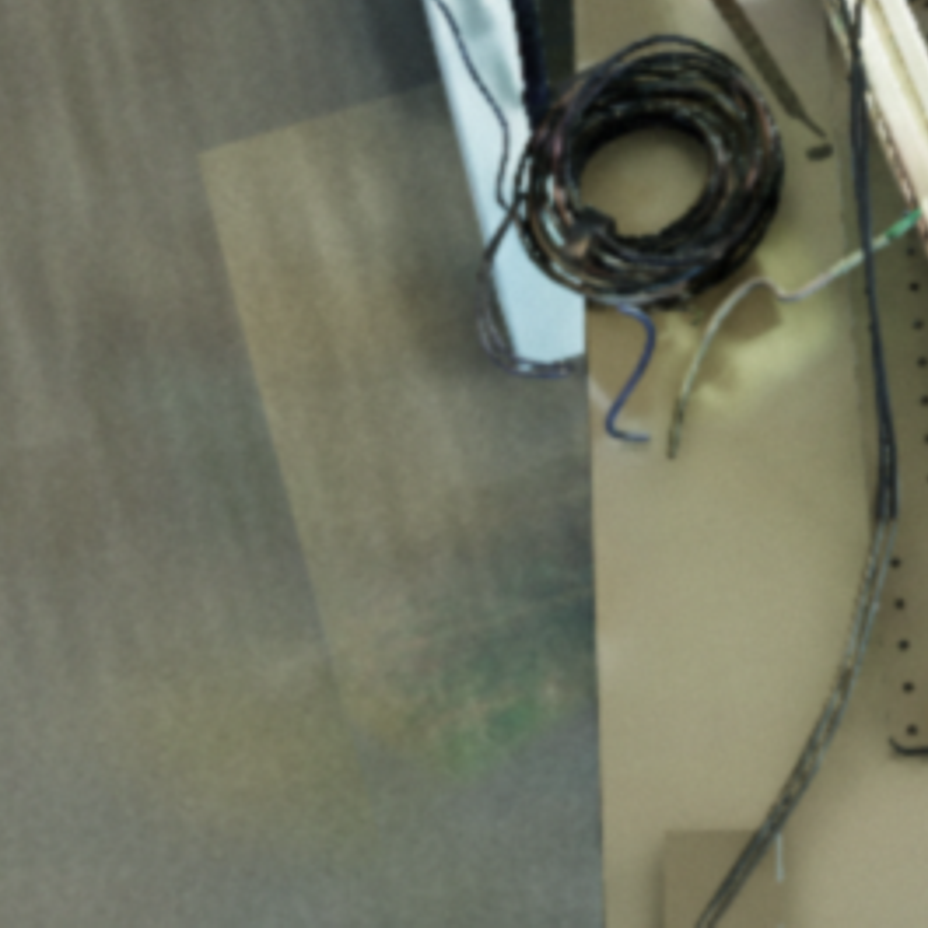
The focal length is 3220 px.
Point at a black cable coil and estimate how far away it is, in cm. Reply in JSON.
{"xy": [667, 267], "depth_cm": 188.0}
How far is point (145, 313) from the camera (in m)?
2.846
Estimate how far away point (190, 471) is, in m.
2.758
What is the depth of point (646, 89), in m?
1.953
